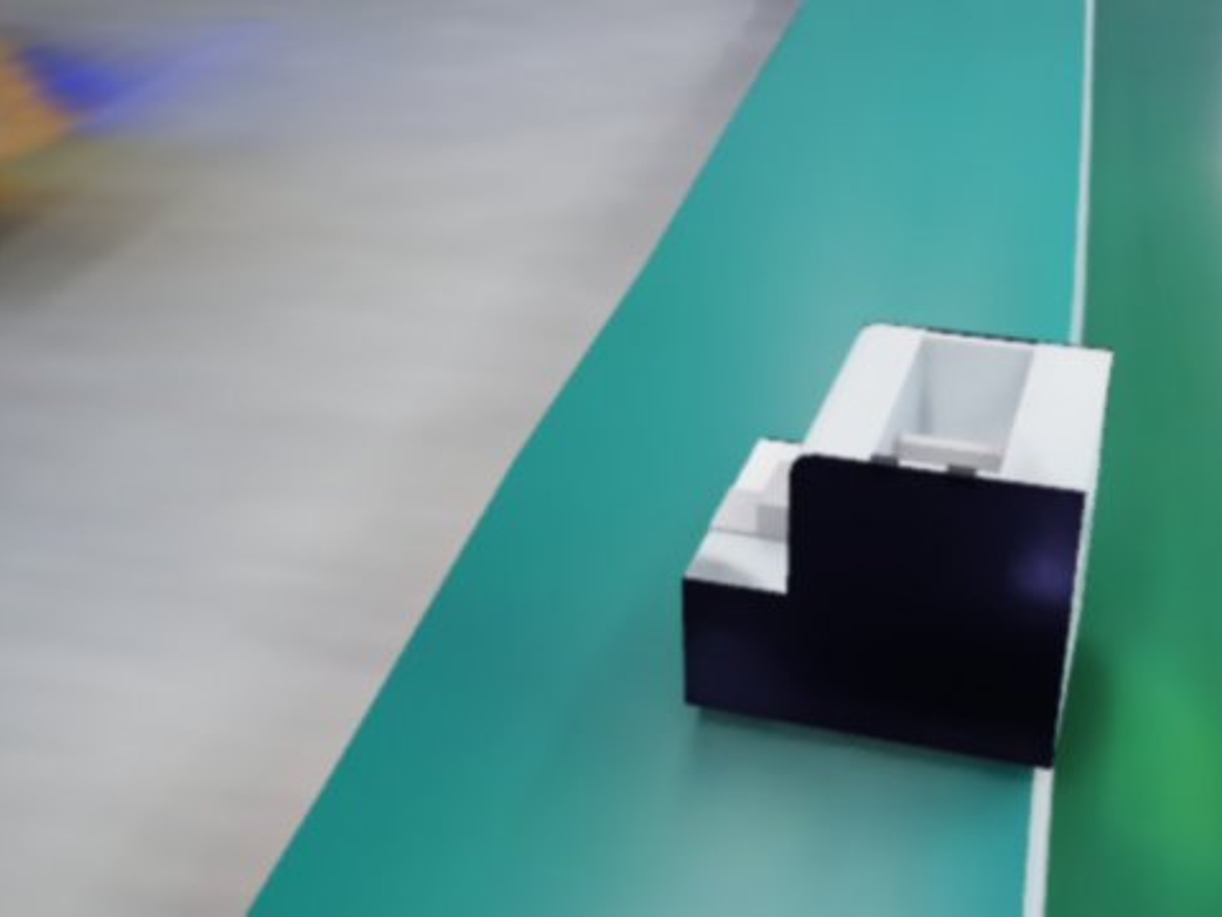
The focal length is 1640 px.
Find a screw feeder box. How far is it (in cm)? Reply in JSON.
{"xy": [955, 518], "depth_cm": 67.3}
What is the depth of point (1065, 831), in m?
0.715
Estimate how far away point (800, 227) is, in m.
1.301
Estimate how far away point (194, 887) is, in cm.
171.4
